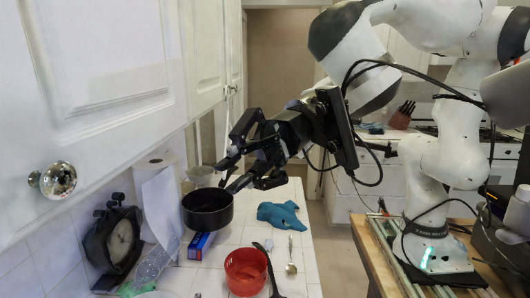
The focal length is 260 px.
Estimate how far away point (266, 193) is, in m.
1.246
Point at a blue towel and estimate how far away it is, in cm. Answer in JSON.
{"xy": [283, 218], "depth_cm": 99.1}
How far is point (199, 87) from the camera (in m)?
0.599
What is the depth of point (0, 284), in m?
0.467
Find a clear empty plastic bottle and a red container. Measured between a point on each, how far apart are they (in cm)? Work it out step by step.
Clear empty plastic bottle: pixel (152, 261), depth ~ 73.5 cm
Red container: pixel (245, 277), depth ~ 73.7 cm
Offset in the image plane ~ 26.9 cm
Depth offset = 73.7 - 73.5 = 0.2 cm
Distance = sqrt(offset in the image plane**2 + depth offset**2) = sqrt(26.9**2 + 0.2**2) = 26.9 cm
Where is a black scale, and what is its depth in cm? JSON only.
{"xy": [110, 239], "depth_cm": 67.9}
